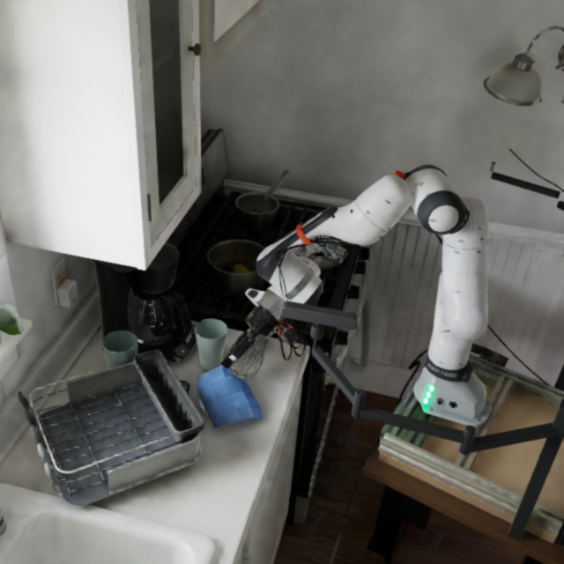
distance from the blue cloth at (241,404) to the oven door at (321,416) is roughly 2.1 feet
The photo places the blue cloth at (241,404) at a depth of 6.0 feet.
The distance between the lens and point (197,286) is 7.8 feet.
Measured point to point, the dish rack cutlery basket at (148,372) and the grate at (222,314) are 1.2 feet apart.
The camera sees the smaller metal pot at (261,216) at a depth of 8.2 feet.
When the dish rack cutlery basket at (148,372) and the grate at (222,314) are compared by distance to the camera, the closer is the dish rack cutlery basket.
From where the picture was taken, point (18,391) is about 5.8 feet away.
